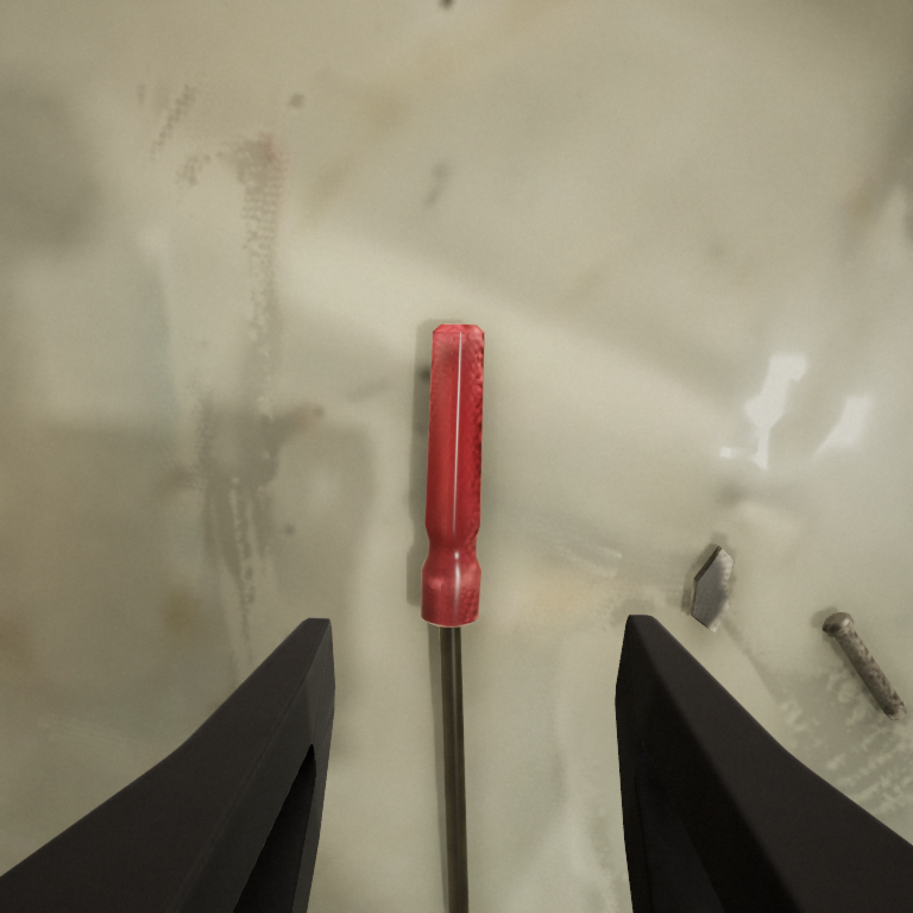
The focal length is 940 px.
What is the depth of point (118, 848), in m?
0.065
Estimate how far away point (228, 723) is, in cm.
8.4
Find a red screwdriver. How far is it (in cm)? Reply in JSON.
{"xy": [457, 361], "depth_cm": 18.9}
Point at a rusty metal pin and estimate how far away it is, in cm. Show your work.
Position in the image: (874, 682)
Opposite edges: (831, 614), (895, 720)
Apparent span = sqrt((895 - 831)**2 + (720 - 614)**2) = 124 px
Real span ~ 2.8 cm
Distance from the camera = focal length * real span / apparent span = 940 * 2.8 / 124 = 21.2 cm
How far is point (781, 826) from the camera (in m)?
0.066
